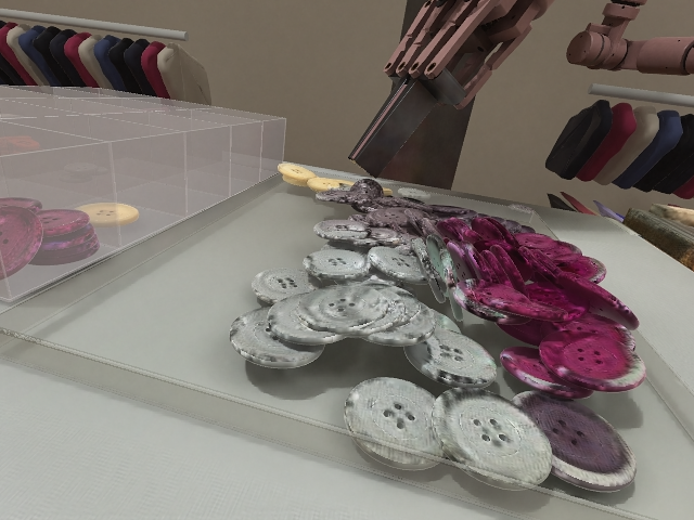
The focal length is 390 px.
Measured in 3D, the distance from pixel (502, 291) to pixel (415, 224) is 6.1 centimetres.
Looking through the camera, pixel (415, 224) is about 18.7 centimetres away.
Comparing how far pixel (573, 466) and pixel (376, 250) are from the camera, the nearer is pixel (573, 466).
The distance from the camera to pixel (247, 327) is 10.8 centimetres.
Measured from the camera, the closer of pixel (502, 291) and pixel (436, 80) is pixel (502, 291).
